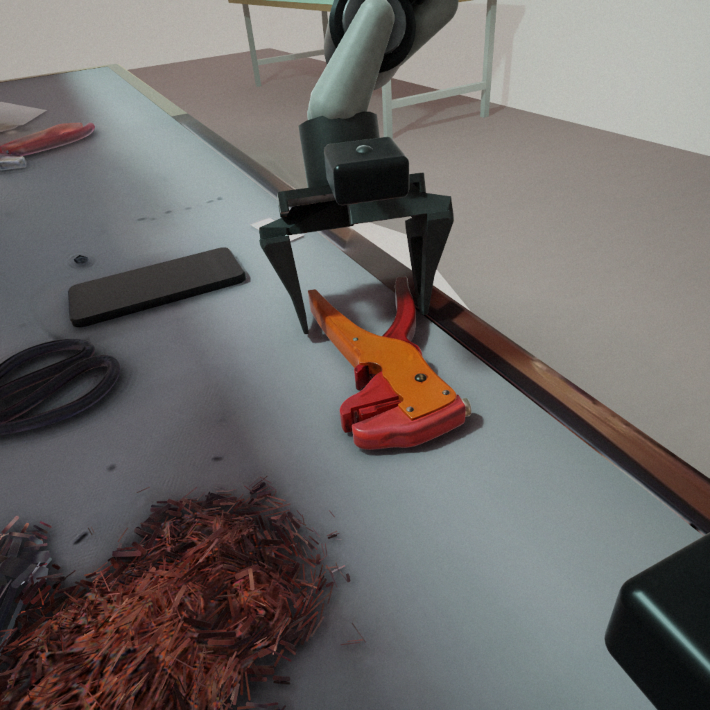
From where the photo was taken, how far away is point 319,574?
0.830 ft

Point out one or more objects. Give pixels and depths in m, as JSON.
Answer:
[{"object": "black phone", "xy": [208, 269], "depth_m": 0.500}]

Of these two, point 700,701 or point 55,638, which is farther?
point 55,638

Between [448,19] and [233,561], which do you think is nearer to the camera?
[233,561]

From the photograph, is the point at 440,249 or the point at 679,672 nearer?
the point at 679,672

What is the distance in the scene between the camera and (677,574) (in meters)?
0.095

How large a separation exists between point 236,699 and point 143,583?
6.6cm

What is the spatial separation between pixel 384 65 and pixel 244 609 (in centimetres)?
33.4

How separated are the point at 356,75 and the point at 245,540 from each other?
28.9 centimetres

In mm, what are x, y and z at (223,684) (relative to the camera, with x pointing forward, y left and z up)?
(218, 53, -134)

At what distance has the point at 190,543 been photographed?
0.267m

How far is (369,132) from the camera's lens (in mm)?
367

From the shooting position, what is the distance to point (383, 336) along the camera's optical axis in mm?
375

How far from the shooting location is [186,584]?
24.7cm

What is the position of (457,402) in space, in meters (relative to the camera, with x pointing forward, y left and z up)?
(0.315, -0.060, -0.028)

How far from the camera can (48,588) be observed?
0.256 m

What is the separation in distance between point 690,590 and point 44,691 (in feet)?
0.791

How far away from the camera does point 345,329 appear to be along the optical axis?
38.2 cm
